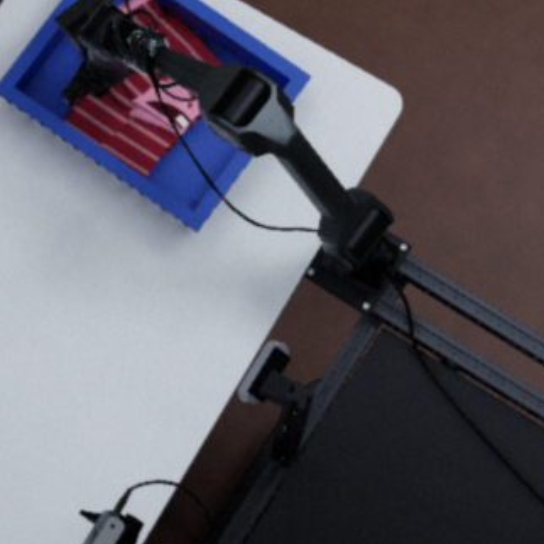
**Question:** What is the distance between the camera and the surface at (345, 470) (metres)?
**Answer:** Around 4.37 m

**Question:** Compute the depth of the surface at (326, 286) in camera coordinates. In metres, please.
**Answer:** Around 4.40 m

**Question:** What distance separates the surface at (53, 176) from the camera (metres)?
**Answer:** Around 4.48 m

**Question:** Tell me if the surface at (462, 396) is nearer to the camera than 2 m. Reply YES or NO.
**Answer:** NO

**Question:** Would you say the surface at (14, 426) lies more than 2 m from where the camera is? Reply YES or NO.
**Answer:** YES

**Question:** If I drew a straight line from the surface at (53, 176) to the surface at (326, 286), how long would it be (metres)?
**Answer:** Around 0.44 m

